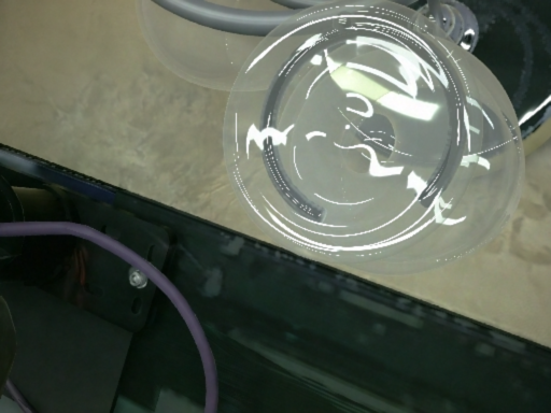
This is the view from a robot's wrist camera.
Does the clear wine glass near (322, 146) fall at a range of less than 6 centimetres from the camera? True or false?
false

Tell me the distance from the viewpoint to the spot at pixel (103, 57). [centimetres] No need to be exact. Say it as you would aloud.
forty-five centimetres

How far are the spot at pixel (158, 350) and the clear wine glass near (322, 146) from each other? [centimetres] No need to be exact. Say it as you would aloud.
thirty-one centimetres

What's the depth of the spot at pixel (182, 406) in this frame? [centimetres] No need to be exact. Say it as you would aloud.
forty-one centimetres

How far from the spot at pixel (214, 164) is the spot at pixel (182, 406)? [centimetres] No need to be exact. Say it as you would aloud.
sixteen centimetres

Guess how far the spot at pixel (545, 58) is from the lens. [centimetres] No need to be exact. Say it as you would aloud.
thirty-two centimetres

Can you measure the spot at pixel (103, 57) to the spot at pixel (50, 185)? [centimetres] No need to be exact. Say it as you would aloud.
ten centimetres

